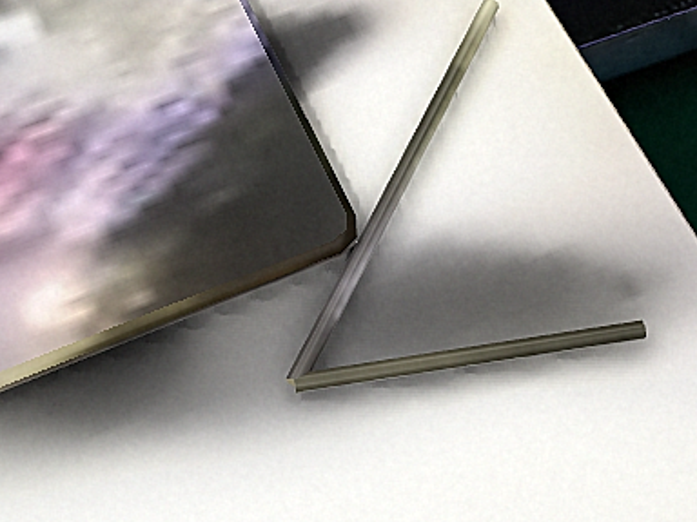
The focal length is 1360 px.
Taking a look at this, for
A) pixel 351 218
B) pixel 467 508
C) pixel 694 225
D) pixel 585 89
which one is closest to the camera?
pixel 467 508

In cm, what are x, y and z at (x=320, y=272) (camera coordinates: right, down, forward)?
(-0.7, 0.3, 35.0)

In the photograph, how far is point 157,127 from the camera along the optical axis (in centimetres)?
35.8

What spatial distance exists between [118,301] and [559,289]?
111 mm

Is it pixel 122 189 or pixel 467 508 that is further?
pixel 122 189

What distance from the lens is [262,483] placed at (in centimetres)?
32.4

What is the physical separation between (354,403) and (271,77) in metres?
0.093

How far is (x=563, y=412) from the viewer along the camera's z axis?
1.089 ft

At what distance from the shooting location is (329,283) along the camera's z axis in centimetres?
34.8

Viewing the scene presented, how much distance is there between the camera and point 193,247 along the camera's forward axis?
34.3cm

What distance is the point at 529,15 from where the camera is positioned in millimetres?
386

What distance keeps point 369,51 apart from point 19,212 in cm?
10.7

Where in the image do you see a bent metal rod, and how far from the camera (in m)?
(532,345), 0.334 m

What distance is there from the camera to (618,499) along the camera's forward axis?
322mm

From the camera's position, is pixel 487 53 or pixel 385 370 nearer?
pixel 385 370

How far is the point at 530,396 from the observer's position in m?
0.334

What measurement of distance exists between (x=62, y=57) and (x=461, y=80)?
0.109 m

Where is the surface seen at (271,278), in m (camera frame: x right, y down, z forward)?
(-0.019, 0.004, 0.341)
